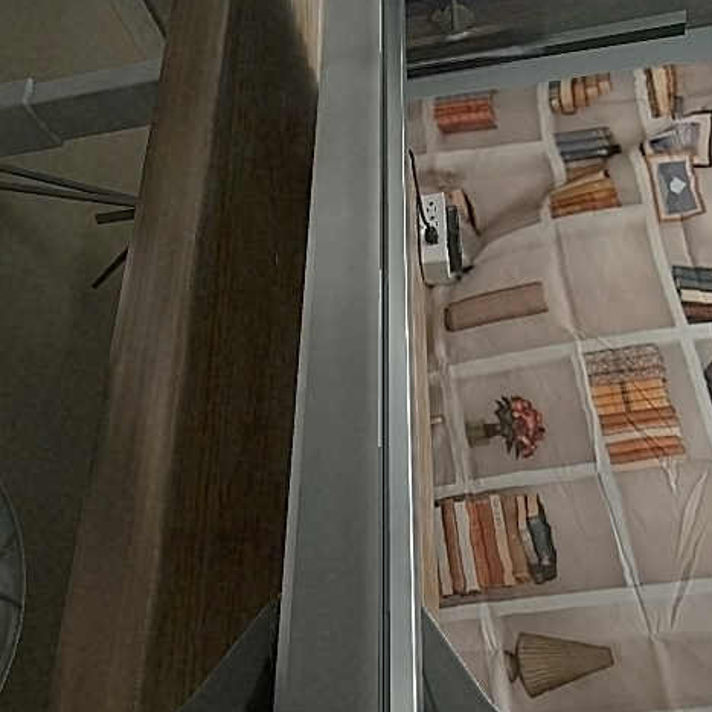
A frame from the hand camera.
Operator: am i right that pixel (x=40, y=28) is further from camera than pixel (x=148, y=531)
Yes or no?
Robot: Yes
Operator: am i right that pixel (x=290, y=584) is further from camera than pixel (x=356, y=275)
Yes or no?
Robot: No
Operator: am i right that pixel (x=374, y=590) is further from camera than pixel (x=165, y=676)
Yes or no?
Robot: No
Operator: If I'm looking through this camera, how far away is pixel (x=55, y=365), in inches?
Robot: Roughly 55.3 inches
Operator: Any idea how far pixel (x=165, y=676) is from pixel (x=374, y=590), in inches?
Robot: Roughly 4.2 inches
